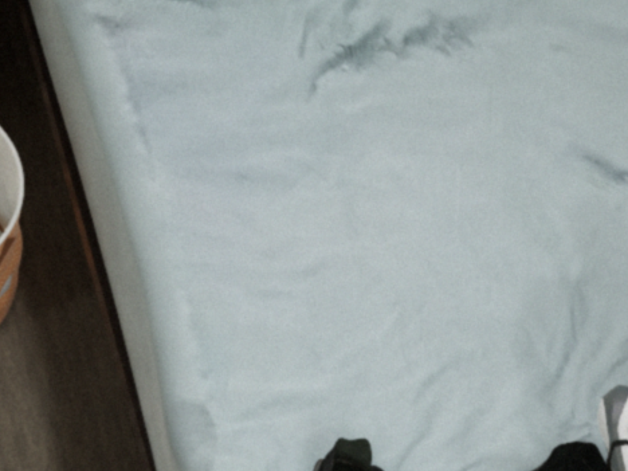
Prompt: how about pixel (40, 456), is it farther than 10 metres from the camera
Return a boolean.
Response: False

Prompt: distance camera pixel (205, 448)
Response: Roughly 4.52 metres.

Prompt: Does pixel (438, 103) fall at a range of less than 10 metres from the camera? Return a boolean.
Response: True

